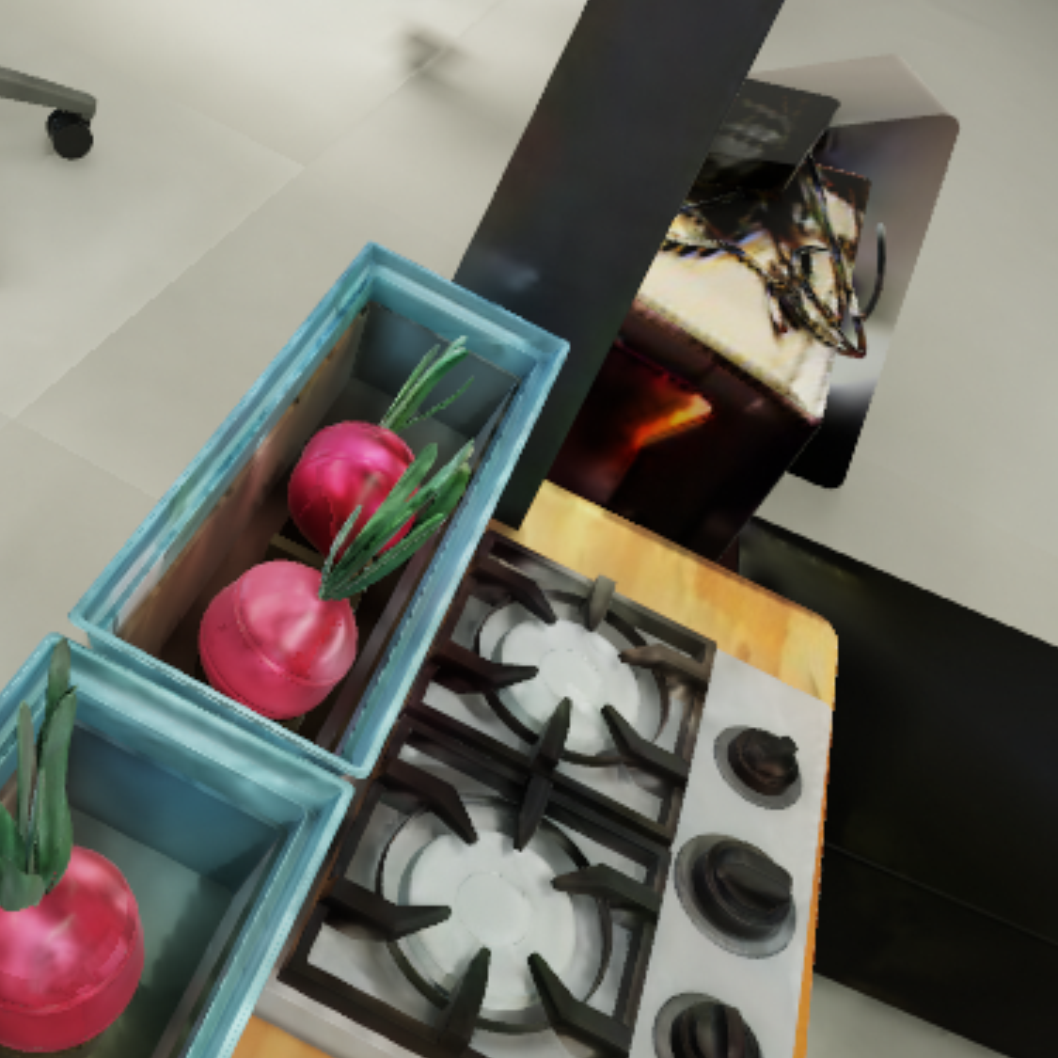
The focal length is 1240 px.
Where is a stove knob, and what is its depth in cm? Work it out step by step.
Pixel: (749, 757)
Edges: (727, 761), (798, 761)
Apparent size = 798 - 727 = 71 px
Physical size: about 3.5 cm
Distance from the camera = focal length * physical size / apparent size = 1240 * 3.5 / 71 = 61.1 cm
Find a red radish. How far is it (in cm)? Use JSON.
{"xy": [49, 966], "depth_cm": 30.4}
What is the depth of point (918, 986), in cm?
121.2
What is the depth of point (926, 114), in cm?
145.8
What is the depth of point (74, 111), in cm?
178.4
